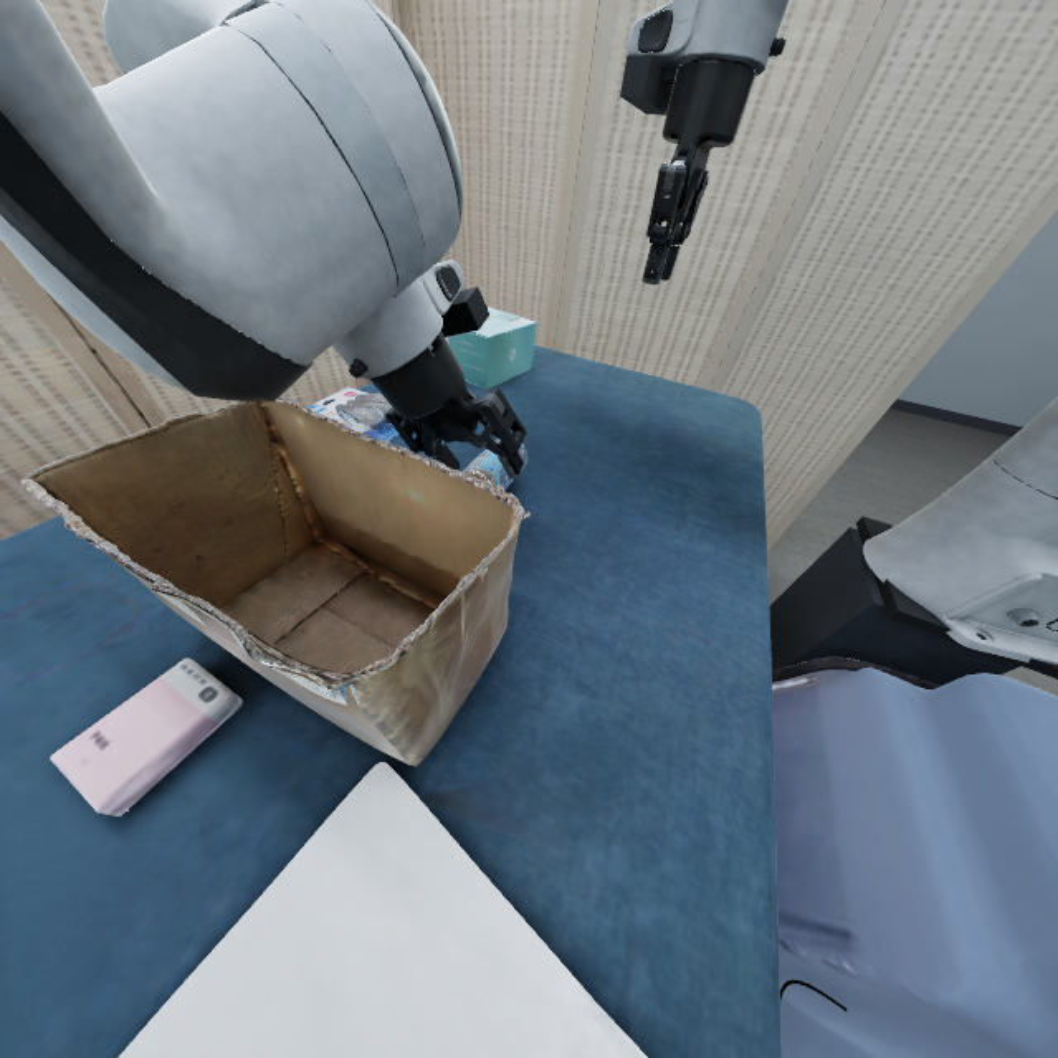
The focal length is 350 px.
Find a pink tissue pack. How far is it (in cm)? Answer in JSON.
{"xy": [138, 748], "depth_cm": 21.4}
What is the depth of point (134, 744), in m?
0.215
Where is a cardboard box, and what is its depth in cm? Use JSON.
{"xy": [379, 534], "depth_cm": 31.8}
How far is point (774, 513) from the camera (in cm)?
137.4
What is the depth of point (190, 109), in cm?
11.4
